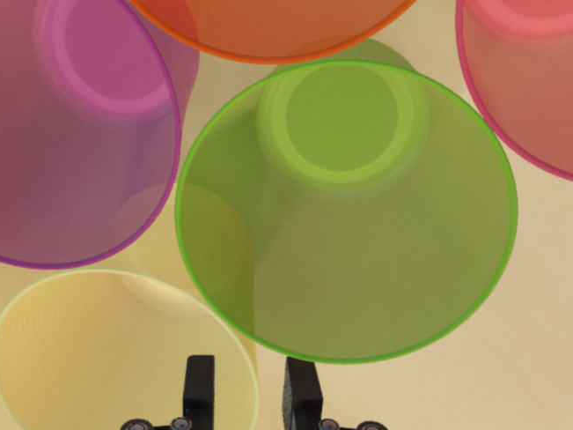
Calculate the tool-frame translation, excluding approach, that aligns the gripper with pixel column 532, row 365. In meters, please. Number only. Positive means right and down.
0.109, 0.041

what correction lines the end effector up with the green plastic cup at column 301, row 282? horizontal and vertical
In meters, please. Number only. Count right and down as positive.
0.015, -0.020

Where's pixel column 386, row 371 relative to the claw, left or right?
right

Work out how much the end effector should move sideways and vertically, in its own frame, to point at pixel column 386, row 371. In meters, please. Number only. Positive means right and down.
0.057, 0.050

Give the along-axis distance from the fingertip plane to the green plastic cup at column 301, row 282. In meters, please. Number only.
0.020

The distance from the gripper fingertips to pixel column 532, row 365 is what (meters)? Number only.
0.130

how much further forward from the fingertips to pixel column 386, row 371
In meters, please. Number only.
0.066

